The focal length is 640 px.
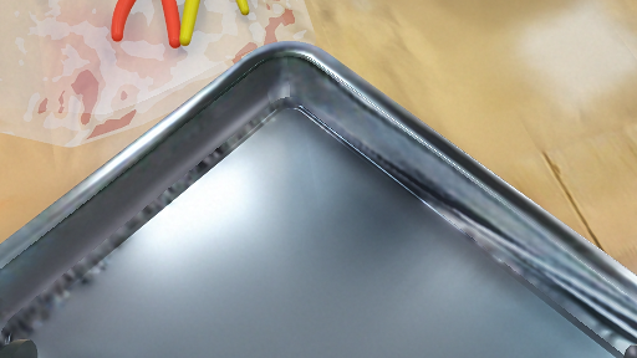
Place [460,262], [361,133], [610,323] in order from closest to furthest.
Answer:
1. [610,323]
2. [460,262]
3. [361,133]

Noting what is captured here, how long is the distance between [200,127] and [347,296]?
0.471ft

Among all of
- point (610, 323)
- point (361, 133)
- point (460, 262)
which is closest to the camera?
point (610, 323)

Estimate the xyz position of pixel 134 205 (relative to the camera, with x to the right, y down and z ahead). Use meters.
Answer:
(-0.117, 0.017, 0.408)

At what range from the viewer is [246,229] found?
412 millimetres

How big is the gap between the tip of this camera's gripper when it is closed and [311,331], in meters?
0.285

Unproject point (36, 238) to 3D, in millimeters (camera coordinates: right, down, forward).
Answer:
(-161, 34, 366)

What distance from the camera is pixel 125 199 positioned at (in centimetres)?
40.0

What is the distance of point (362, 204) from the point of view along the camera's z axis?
42.0cm

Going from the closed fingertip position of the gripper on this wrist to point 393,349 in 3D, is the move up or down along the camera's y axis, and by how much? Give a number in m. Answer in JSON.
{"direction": "down", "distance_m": 0.077}

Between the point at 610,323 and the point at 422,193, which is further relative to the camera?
the point at 422,193

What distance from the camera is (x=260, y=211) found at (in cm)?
41.8

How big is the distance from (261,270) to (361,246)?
6.4 centimetres

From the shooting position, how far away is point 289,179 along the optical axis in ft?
1.410

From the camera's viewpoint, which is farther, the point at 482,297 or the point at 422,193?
the point at 422,193

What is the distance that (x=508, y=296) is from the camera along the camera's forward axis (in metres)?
0.387

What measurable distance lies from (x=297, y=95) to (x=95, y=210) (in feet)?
0.523

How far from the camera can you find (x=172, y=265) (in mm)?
400

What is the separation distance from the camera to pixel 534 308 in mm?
382

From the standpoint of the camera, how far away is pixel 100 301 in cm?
38.9

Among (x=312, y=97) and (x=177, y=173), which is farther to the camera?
(x=312, y=97)

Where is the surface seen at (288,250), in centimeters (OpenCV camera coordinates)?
(-1.9, 4.5, 40.4)

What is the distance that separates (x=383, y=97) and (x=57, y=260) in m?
0.224

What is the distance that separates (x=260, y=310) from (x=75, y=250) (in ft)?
0.390

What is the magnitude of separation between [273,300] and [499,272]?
0.459 ft

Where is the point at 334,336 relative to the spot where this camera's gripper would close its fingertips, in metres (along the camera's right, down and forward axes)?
(0.007, 0.070, 0.275)

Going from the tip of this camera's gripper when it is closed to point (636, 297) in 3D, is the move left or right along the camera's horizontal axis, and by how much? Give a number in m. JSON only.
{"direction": "right", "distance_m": 0.168}
